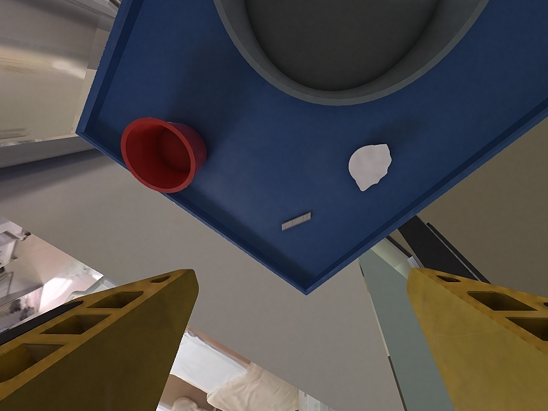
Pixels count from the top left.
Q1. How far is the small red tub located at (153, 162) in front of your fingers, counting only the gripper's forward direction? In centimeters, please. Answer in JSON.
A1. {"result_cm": 13.8}

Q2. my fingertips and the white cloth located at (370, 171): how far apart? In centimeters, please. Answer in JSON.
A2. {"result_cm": 14.4}

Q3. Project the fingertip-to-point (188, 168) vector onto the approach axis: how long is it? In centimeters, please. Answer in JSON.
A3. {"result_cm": 14.9}

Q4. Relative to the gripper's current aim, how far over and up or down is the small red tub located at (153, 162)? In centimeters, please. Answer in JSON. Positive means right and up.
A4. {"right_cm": -15.7, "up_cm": 1.5}

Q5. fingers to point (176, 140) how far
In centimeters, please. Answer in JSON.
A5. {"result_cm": 20.3}

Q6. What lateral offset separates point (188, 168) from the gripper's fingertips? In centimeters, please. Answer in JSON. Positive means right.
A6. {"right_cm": -12.6}

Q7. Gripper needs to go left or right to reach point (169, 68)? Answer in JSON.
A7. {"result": "left"}

